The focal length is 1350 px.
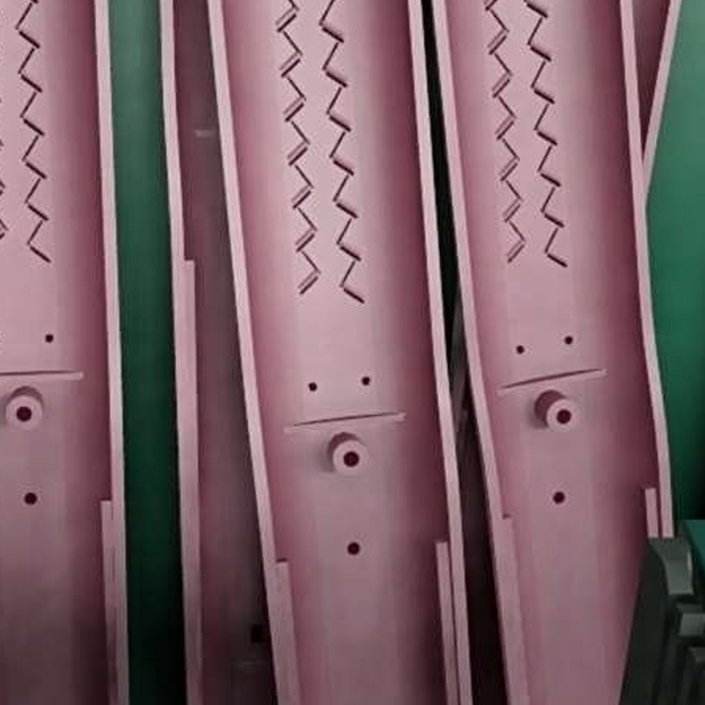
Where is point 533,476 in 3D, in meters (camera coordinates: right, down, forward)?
(0.028, 0.019, 0.213)

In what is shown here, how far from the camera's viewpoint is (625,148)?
19.9 centimetres

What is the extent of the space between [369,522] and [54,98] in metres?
0.077

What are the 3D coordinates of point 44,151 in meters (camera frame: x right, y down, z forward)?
(-0.045, -0.029, 0.192)

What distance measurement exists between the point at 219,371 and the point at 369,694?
54 mm

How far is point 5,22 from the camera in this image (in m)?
0.187

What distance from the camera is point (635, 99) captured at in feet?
0.643

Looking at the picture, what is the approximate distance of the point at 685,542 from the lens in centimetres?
12.4

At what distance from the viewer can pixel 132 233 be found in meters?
0.202

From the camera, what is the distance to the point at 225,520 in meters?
0.212

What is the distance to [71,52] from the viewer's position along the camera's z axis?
0.188m

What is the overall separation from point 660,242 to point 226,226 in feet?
0.238

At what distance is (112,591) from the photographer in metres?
0.202

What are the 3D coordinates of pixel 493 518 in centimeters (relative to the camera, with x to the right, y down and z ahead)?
(2.1, 2.5, 20.3)

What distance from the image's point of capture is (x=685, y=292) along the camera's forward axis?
0.747 feet

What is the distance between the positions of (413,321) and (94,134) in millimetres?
53

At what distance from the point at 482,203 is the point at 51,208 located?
6.3cm

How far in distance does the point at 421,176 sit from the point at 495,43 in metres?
0.024
